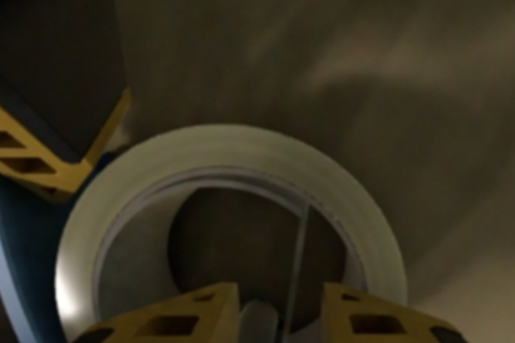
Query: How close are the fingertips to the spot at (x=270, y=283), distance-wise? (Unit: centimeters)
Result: 5.3 cm
